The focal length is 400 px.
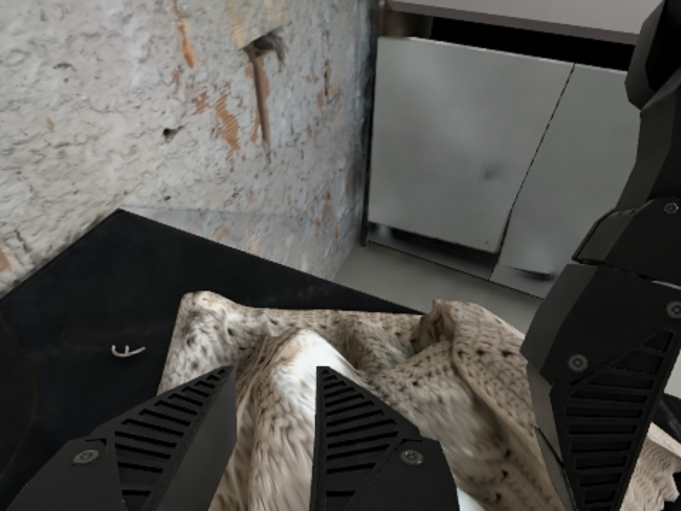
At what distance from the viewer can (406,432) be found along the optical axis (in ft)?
0.319

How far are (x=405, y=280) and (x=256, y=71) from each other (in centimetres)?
87.5

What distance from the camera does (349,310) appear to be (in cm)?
35.6

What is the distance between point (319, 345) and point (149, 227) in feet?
0.942

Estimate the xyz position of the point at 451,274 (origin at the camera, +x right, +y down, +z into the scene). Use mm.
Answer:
(374, 65, 1362)

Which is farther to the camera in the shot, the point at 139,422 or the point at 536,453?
the point at 536,453

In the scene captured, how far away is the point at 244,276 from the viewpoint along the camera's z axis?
1.244ft

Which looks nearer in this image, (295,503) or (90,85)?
(295,503)

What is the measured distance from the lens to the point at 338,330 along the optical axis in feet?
1.052

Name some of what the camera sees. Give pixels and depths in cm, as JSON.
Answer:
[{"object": "grey panel", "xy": [471, 148], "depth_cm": 100.3}]

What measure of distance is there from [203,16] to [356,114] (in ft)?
2.054

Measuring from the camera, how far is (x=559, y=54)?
3.945 feet

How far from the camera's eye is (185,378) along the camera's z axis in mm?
245

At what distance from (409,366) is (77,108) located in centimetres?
38.3

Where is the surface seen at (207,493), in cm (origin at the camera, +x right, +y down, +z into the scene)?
(-3.5, 6.2, 10.4)

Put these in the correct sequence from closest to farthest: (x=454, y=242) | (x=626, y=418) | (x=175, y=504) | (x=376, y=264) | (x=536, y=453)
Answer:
(x=175, y=504) < (x=626, y=418) < (x=536, y=453) < (x=454, y=242) < (x=376, y=264)

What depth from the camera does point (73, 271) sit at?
14.87 inches

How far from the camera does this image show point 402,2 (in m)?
0.863
